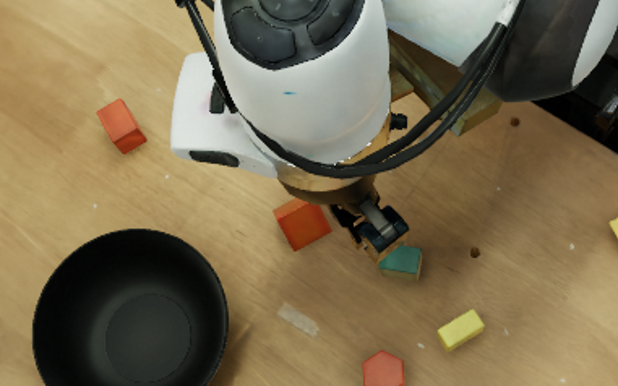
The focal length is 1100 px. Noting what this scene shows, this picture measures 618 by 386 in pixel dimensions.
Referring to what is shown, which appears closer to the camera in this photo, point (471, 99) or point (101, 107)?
point (471, 99)

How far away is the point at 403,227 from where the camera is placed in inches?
28.46

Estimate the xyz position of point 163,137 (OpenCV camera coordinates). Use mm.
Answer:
(-141, -54, 1061)

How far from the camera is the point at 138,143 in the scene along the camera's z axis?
41.47 inches

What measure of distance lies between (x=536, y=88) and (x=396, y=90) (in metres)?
0.133

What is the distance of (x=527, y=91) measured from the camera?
55.7cm

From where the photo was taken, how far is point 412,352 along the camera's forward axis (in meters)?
0.972

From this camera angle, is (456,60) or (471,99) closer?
(471,99)

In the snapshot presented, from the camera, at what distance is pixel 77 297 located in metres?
0.996

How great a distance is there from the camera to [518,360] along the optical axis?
959 mm

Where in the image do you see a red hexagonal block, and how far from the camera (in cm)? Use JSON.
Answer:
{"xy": [390, 372], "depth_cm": 94.0}

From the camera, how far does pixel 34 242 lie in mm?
1043

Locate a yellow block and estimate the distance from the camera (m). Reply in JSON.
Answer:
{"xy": [469, 318], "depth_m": 0.945}

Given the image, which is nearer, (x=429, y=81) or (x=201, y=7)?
(x=429, y=81)

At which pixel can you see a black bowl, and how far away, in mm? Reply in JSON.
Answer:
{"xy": [158, 334], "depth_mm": 998}

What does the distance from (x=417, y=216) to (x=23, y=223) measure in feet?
1.229

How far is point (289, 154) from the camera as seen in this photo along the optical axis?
589 mm

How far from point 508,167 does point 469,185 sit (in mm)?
40

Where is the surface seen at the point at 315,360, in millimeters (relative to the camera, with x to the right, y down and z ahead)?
(6, 149, 980)

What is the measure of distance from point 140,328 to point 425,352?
25.8 centimetres
